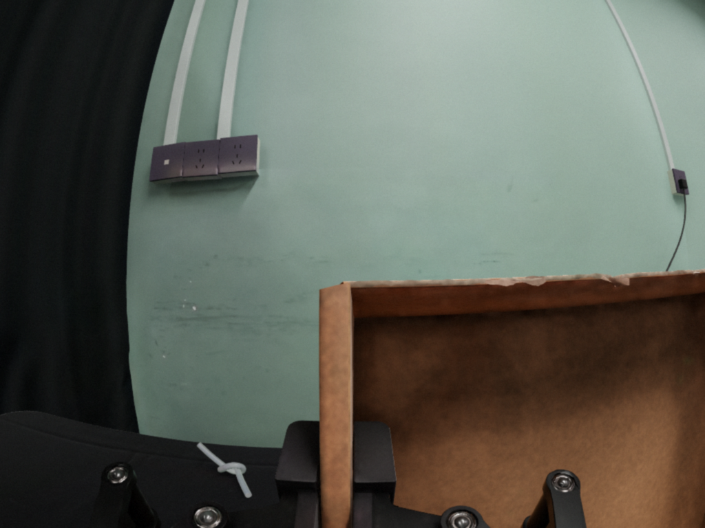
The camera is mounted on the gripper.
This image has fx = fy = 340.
What's the range from the camera to the white knotted tube @ (x=236, y=469)? Give it in inches. Format: JSON -> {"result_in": 12.5}
What's the camera depth reading for the spot at pixel (x=256, y=512)? Give it in inches. Format: JSON -> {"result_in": 1.9}
Estimate the distance between the camera and the spot at pixel (x=300, y=384). Give it in inches. Format: JSON -> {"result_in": 27.6}
